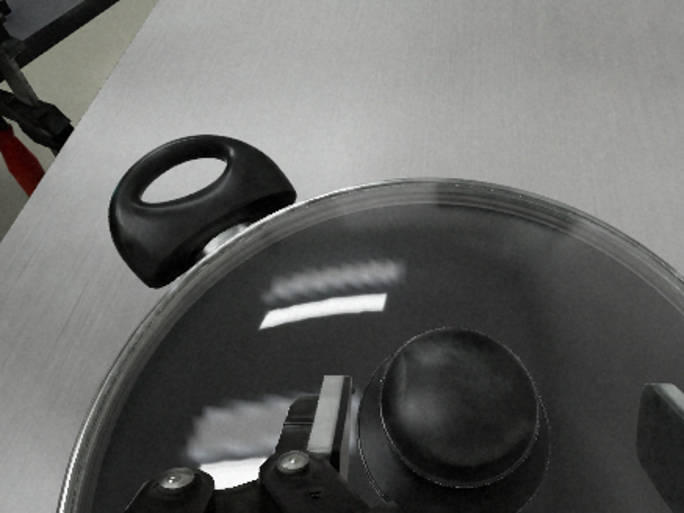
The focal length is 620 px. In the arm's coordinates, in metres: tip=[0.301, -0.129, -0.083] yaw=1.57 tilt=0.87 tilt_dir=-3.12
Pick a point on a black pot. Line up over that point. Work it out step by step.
Black pot: pixel (165, 241)
Where the gripper would land: (486, 409)
Gap right in the picture ≈ -0.124 m
Gap up in the picture ≈ 0.092 m
Picture right, in the arm's axes = (cos(yaw), sin(yaw)) = (cos(1.57), sin(1.57)) = (0.001, 1.000)
Picture up, in the arm's axes = (-sin(yaw), cos(yaw)) = (-1.000, 0.001)
Move = gap right * picture right + gap up * picture up = -0.124 * (0.001, 1.000) + 0.092 * (-1.000, 0.001) = (-0.092, -0.124) m
New position = tip + move = (0.301, -0.129) + (-0.092, -0.124) = (0.209, -0.253) m
Distance to move = sqrt((-0.092)^2 + (-0.124)^2) = 0.154 m
Already lined up (within 0.02 m)? 0.154 >= 0.02, so no
